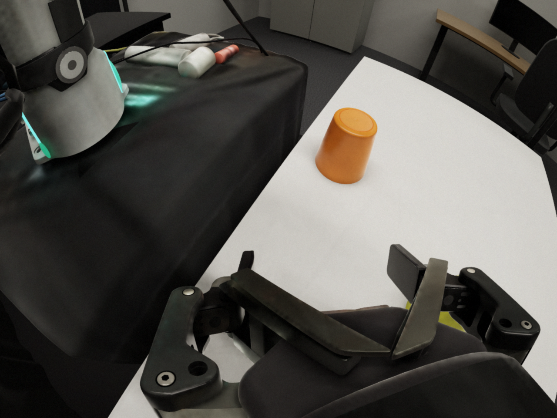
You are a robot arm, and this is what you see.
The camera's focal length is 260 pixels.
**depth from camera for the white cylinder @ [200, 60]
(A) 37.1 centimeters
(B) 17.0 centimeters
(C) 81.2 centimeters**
A

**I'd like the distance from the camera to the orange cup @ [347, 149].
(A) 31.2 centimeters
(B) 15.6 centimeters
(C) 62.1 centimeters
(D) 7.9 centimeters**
A

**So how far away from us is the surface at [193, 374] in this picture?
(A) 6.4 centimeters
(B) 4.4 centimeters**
A

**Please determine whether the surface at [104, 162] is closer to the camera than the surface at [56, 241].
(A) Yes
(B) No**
B

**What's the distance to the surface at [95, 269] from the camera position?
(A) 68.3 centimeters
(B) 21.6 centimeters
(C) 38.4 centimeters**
B

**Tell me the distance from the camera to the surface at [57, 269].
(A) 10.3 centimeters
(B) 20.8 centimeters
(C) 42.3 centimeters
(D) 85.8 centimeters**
B

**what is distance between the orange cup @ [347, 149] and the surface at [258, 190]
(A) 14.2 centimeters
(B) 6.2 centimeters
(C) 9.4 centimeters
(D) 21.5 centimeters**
D

